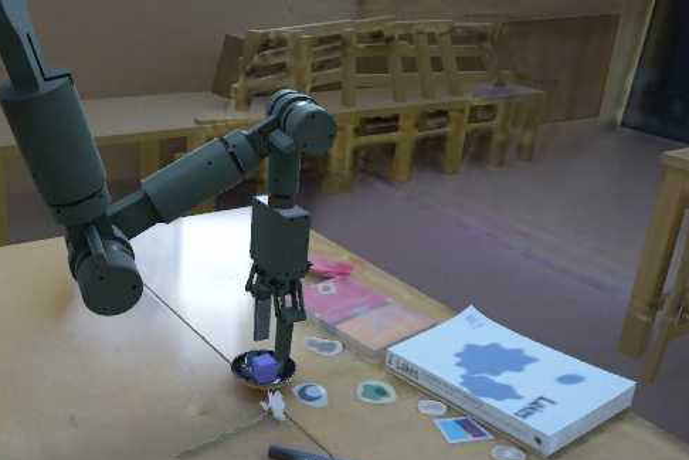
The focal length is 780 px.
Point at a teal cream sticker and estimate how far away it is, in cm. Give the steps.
Pixel: (382, 389)
Opposite edges: (357, 391), (395, 391)
Span in pixels = 395 - 357 = 38 px
Actual span: about 5.7 cm
Depth = focal length * actual span / span in pixels = 780 * 5.7 / 38 = 117.0 cm
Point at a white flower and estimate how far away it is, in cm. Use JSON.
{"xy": [277, 398], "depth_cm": 107.8}
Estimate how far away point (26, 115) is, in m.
0.769
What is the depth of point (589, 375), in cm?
116.7
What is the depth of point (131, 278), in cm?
86.6
